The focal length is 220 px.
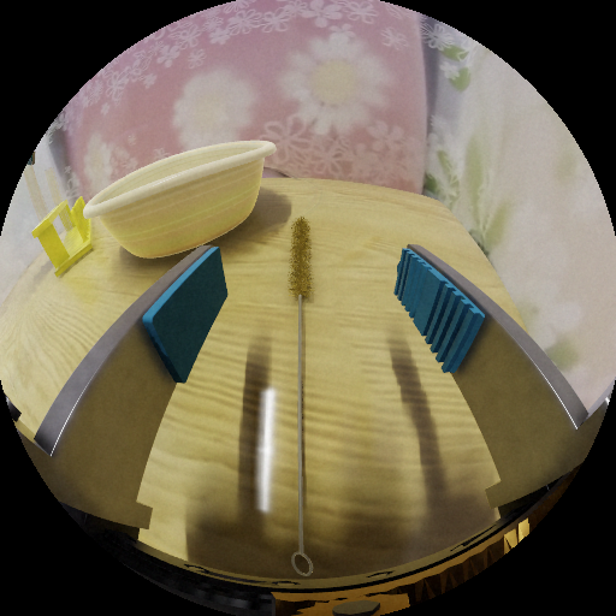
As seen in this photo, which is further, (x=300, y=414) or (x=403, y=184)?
(x=403, y=184)

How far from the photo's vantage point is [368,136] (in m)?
0.27

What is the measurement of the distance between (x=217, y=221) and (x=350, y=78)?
0.31 m

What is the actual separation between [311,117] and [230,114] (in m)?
0.15

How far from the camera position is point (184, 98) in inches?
8.74

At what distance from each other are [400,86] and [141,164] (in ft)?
1.76

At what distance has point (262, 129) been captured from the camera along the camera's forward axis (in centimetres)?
28.0

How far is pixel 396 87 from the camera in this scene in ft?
0.64

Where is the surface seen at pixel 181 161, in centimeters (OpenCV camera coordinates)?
(-19.3, -22.2, 23.9)

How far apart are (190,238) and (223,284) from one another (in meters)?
0.12

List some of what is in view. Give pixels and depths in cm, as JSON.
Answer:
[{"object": "tube brush", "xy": [300, 232], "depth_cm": 18.9}, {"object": "cream bowl", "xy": [221, 175], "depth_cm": 14.0}, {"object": "yellow test tube rack", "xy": [72, 243], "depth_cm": 21.7}]

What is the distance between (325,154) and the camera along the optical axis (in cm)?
30.6

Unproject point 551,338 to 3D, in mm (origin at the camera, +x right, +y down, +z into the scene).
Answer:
(215, 27, 103)

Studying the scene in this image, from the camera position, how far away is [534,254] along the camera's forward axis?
0.12 metres

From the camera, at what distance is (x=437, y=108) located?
8.20 inches

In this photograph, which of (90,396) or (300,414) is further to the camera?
(300,414)

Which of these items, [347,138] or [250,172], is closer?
[250,172]

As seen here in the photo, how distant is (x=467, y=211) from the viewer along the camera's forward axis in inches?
9.93
